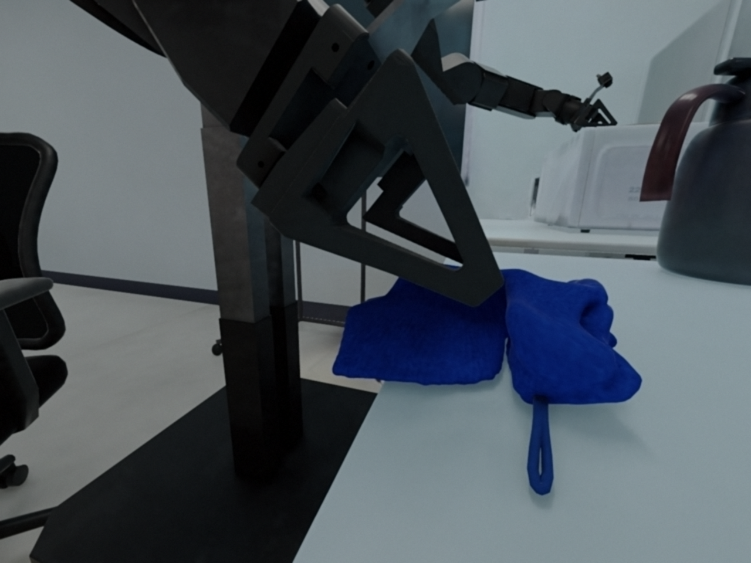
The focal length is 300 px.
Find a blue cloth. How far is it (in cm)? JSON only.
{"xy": [413, 323], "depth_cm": 15.4}
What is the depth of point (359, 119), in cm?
8.8
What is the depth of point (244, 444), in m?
0.62
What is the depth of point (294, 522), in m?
0.55
